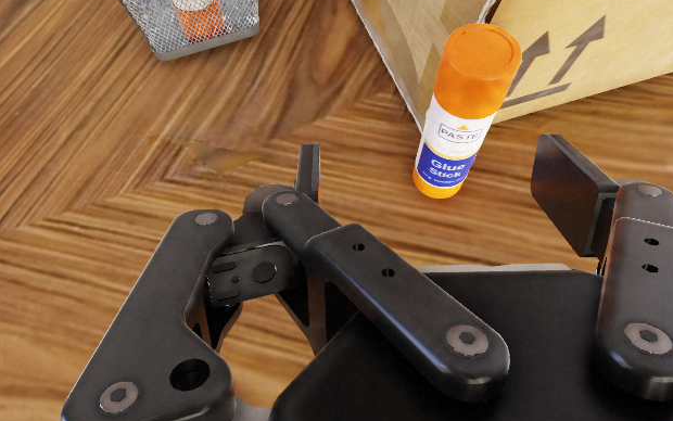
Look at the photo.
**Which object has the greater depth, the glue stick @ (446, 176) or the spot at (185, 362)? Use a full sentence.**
Comparing the glue stick @ (446, 176) with the spot at (185, 362), the object at greater depth is the glue stick @ (446, 176).

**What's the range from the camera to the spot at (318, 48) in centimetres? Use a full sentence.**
The spot at (318, 48) appears at a camera distance of 30cm.

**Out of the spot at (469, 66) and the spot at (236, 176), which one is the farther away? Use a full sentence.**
Of the spot at (469, 66) and the spot at (236, 176), the one with the larger depth is the spot at (236, 176).

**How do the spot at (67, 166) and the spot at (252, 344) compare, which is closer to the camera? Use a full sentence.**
Between the spot at (67, 166) and the spot at (252, 344), the lens is nearest to the spot at (252, 344).

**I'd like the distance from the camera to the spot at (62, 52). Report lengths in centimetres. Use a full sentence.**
The distance between the lens and the spot at (62, 52) is 30cm.

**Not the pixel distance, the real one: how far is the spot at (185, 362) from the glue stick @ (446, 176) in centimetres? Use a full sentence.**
Measured in 3D, the distance from the spot at (185, 362) to the glue stick @ (446, 176) is 18cm.

